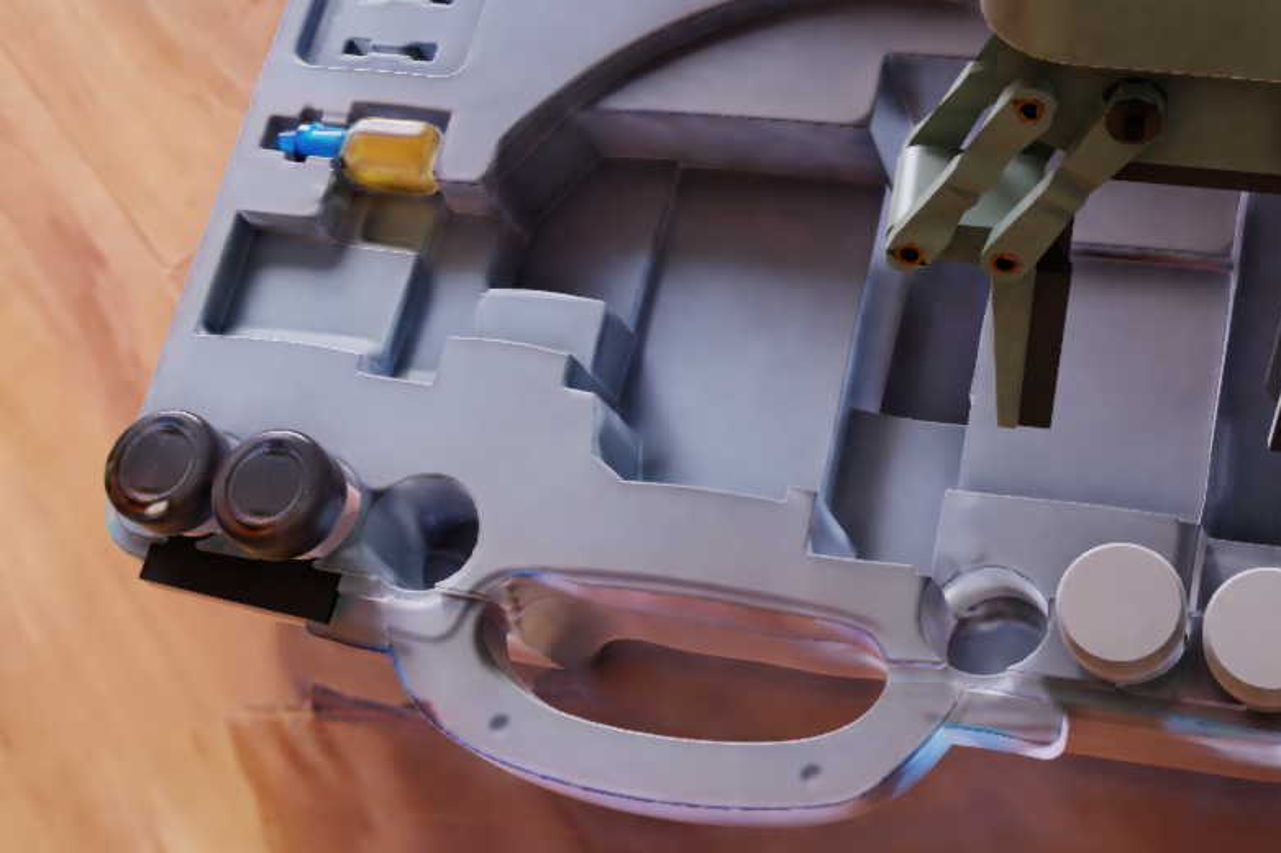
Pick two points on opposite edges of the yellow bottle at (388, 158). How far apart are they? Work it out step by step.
Real size ~ 2.4 cm
Edge pixels: (385, 191), (393, 118)
Size in pixels = sqrt((393 - 385)**2 + (191 - 118)**2) = 73 px
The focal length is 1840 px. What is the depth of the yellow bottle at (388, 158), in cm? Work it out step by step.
Distance from the camera = focal length * real size / size in pixels = 1840 * 2.4 / 73 = 60.5 cm
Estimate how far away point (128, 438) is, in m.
0.525
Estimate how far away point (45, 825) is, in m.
0.608
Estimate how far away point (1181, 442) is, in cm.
52.0
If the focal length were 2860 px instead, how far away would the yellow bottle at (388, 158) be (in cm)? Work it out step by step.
Distance from the camera = focal length * real size / size in pixels = 2860 * 2.4 / 73 = 94.0 cm
